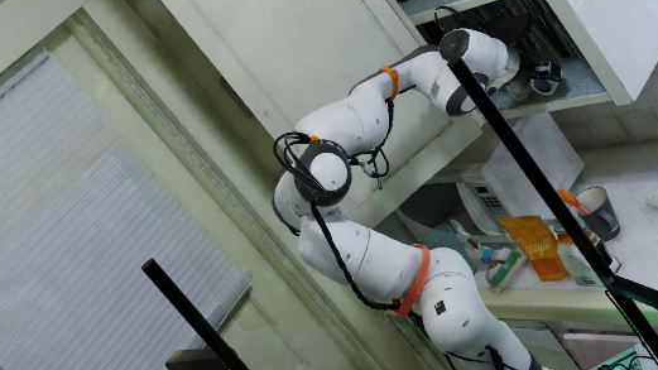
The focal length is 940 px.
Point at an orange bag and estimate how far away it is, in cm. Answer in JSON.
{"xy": [533, 231], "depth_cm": 216.7}
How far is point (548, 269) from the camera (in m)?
2.188
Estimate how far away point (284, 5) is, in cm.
208.0
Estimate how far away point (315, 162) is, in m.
1.642
